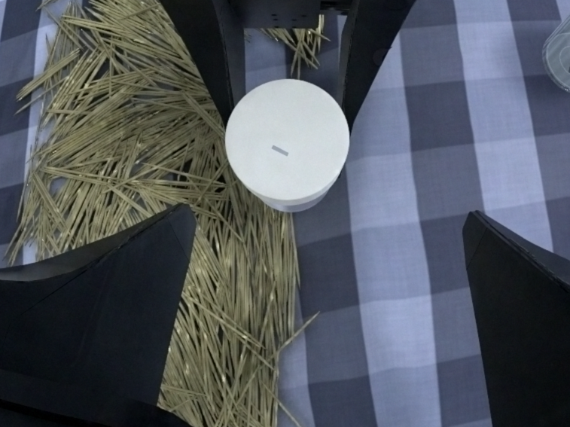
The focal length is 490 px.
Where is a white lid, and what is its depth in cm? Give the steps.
Location: (293, 134)
Edges: (243, 97), (331, 185)
Size in pixels = sqrt((331 - 243)**2 + (185 - 97)**2) = 124 px
Actual size ~ 5.1 cm
Depth = focal length * actual size / size in pixels = 490 * 5.1 / 124 = 20.2 cm
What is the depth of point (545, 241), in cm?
27.8
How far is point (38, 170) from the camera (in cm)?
29.2
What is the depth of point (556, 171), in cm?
28.6
